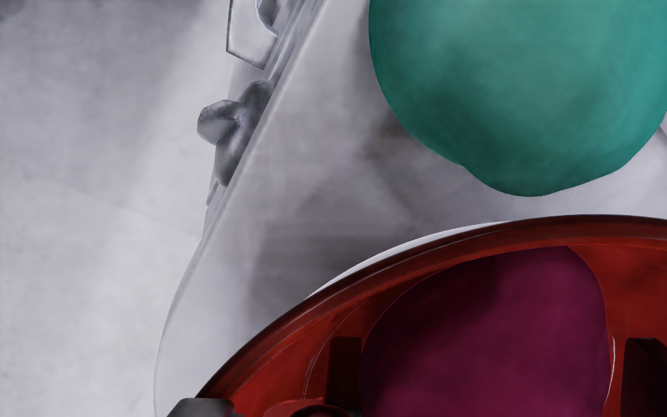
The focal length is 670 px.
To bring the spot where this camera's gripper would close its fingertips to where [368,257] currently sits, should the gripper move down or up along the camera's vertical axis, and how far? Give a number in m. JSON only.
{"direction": "up", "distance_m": 0.024}

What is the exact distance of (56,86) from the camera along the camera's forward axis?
0.598 m

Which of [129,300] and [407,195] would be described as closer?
[407,195]

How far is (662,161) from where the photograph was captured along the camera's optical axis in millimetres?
193

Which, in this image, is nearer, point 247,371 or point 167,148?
point 247,371

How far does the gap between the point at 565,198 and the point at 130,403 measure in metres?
0.669

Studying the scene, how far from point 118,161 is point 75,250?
108 millimetres

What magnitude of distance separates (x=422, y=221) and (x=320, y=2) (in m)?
0.067

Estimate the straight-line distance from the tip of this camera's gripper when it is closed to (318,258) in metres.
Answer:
0.058

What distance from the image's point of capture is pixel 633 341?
0.151 m

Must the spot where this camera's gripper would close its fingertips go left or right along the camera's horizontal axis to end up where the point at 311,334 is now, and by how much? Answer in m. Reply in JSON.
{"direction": "left", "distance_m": 0.042}

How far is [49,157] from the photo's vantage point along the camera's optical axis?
0.625 m

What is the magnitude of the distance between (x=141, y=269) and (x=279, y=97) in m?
0.547

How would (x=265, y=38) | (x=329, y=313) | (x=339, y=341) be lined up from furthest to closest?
(x=265, y=38) → (x=339, y=341) → (x=329, y=313)

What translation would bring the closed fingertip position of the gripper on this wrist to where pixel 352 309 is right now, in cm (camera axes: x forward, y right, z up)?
(0.8, -3.2, 1.3)

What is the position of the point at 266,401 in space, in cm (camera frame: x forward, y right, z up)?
(16.8, -1.7, -4.8)

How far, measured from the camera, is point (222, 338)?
0.205 meters

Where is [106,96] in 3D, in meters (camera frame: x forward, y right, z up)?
(0.606, -0.204, 0.100)

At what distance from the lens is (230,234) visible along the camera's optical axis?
0.191 m

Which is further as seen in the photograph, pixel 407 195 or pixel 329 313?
pixel 407 195

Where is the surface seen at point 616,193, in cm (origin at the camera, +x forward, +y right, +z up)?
(19.6, 8.2, 0.4)

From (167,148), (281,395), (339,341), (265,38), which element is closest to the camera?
(339,341)

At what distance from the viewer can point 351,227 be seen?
19.3 centimetres

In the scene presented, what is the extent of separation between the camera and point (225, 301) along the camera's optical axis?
0.200 meters

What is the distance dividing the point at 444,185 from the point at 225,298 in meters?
0.072

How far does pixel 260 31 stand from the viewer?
27.8 cm

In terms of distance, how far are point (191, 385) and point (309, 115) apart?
0.311 ft
